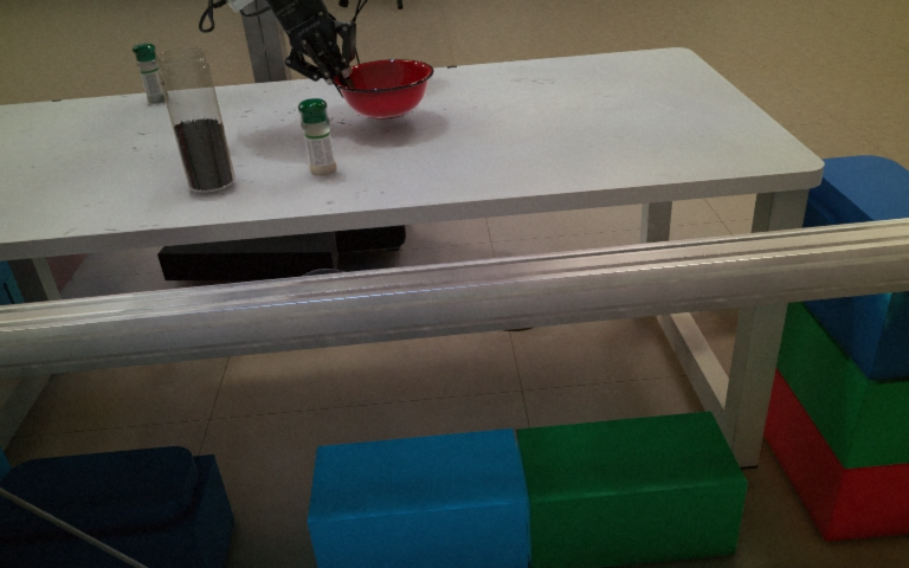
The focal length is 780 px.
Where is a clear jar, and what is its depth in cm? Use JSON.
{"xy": [194, 102], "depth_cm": 100.5}
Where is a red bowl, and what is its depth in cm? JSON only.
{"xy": [379, 92], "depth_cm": 115.2}
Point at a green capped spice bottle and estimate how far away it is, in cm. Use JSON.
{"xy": [315, 150], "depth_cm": 107.1}
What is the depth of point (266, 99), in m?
1.401
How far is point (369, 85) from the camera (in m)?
1.273
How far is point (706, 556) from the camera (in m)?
1.151
